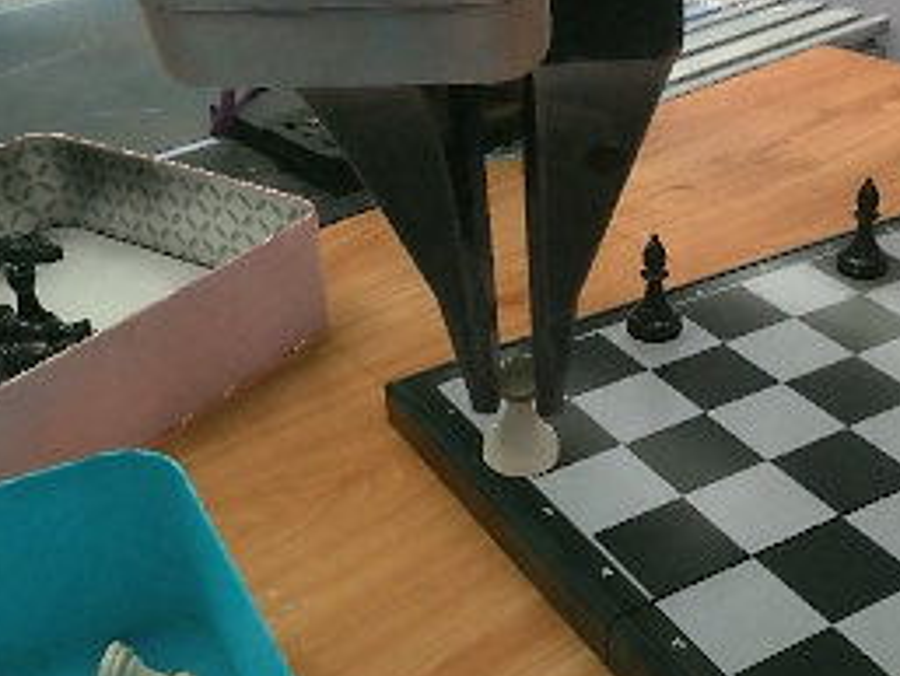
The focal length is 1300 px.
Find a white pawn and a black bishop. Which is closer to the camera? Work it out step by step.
White pawn: pixel (506, 453), depth ≈ 27.6 cm
Black bishop: pixel (866, 257), depth ≈ 49.1 cm
Depths: 27.6 < 49.1
Closer: white pawn
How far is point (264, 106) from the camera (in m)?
0.683
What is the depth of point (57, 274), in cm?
55.1
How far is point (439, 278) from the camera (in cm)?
23.9
